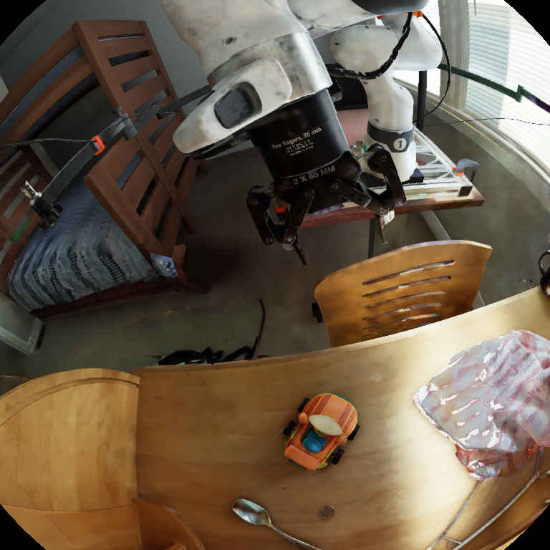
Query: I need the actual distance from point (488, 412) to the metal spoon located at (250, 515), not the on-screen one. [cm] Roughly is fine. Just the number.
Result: 41
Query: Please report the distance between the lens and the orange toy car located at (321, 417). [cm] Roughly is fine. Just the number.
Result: 29
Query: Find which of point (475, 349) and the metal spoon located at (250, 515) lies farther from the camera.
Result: point (475, 349)
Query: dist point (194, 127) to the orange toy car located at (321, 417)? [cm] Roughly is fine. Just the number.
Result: 34
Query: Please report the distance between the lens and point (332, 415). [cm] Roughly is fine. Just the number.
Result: 29
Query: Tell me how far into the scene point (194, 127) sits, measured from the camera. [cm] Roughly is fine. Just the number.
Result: 12
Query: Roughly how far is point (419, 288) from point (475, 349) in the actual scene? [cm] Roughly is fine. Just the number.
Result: 19
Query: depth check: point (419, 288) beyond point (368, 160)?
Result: yes
